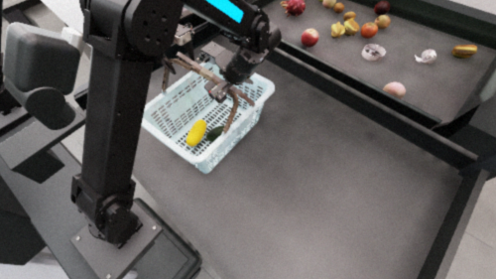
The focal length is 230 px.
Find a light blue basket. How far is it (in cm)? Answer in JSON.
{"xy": [230, 131], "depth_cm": 69.7}
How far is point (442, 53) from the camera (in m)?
1.09
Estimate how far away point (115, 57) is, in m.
0.23
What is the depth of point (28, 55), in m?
0.37
